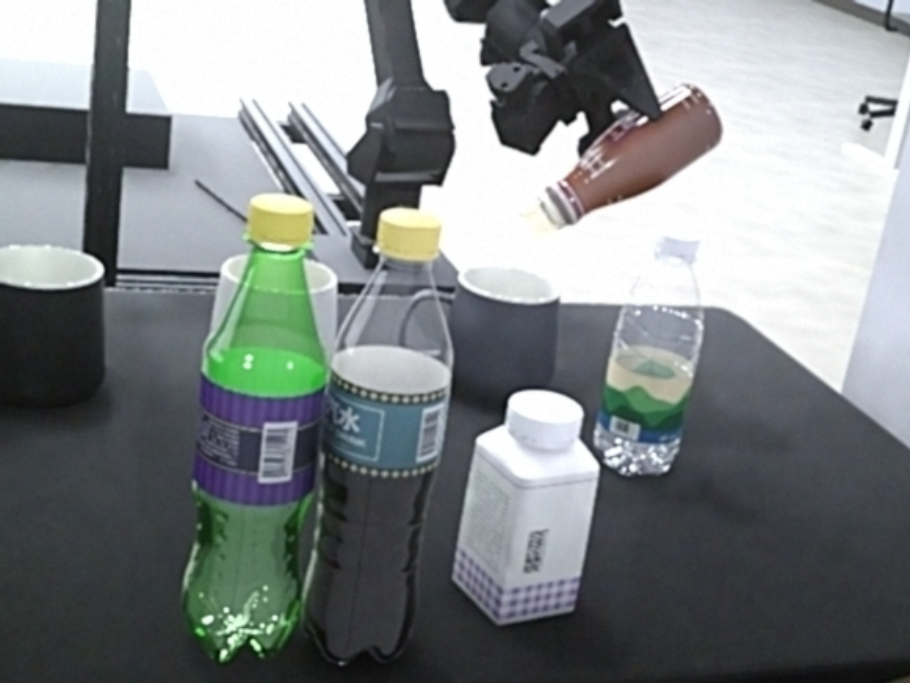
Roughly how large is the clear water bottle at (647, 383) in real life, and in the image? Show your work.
True size ≈ 17.9 cm
Opposite edges: (630, 474), (679, 227)
Apparent size = √((679 - 630)² + (474 - 227)²) = 252 px
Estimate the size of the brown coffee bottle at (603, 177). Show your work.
True size ≈ 16.8 cm
Opposite edges: (527, 228), (712, 105)
Apparent size = √((712 - 527)² + (228 - 105)²) = 222 px
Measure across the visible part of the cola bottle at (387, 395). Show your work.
True size ≈ 24.1 cm
Opposite edges: (349, 660), (414, 210)
Apparent size = √((414 - 349)² + (660 - 210)²) = 455 px
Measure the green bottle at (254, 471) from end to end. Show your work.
True size ≈ 23.6 cm
Opposite edges: (236, 650), (282, 196)
Apparent size = √((282 - 236)² + (650 - 196)²) = 456 px
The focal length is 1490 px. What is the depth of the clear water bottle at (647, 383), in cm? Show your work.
Distance = focal length × true size / apparent size = 1490 × 17.9 / 252 = 105.8 cm
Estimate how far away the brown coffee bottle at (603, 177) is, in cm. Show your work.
Distance = focal length × true size / apparent size = 1490 × 16.8 / 222 = 112.8 cm
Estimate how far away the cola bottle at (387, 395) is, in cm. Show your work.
Distance = focal length × true size / apparent size = 1490 × 24.1 / 455 = 78.9 cm
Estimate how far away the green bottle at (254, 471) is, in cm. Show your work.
Distance = focal length × true size / apparent size = 1490 × 23.6 / 456 = 77.1 cm
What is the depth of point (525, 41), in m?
1.207
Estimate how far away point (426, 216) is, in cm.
73.2
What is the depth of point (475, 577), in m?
0.872
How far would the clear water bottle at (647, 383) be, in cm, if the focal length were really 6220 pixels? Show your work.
Distance = focal length × true size / apparent size = 6220 × 17.9 / 252 = 441.8 cm
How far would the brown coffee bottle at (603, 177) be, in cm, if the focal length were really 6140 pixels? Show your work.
Distance = focal length × true size / apparent size = 6140 × 16.8 / 222 = 464.6 cm
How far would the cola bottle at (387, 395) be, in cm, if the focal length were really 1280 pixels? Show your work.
Distance = focal length × true size / apparent size = 1280 × 24.1 / 455 = 67.8 cm
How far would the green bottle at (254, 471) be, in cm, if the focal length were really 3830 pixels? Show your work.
Distance = focal length × true size / apparent size = 3830 × 23.6 / 456 = 198.2 cm
